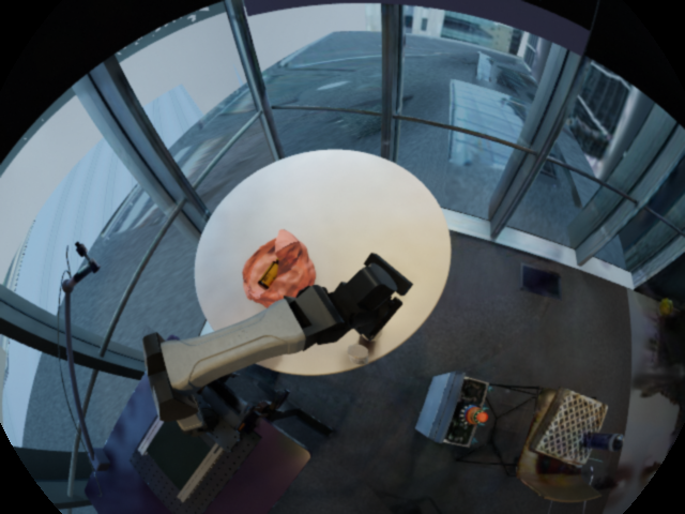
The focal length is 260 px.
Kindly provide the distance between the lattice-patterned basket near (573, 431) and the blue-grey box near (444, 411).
approx 632 millimeters
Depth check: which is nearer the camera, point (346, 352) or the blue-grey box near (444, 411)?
Looks like point (346, 352).
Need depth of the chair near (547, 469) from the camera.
The chair near (547, 469) sits about 599 millimeters away.
